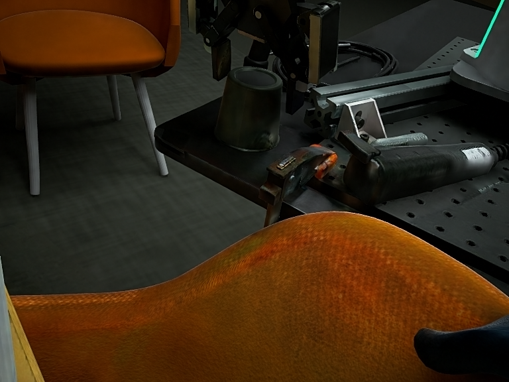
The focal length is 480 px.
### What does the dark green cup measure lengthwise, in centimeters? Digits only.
8.4

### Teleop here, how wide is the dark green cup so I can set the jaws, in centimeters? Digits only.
5.9

